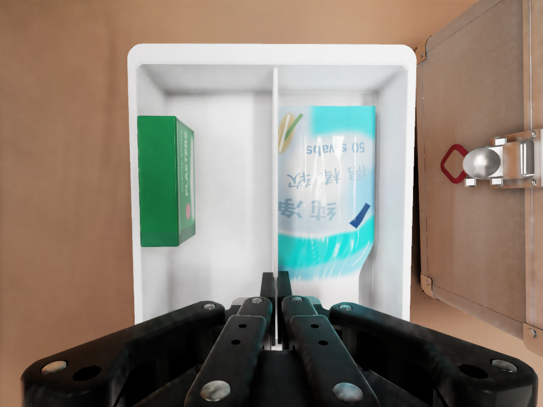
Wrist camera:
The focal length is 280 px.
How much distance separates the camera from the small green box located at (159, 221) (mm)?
137 mm
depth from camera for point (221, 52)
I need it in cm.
13.6 cm
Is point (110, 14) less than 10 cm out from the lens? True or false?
False
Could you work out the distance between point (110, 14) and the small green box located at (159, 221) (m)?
0.201 m
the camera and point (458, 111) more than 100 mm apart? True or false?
True
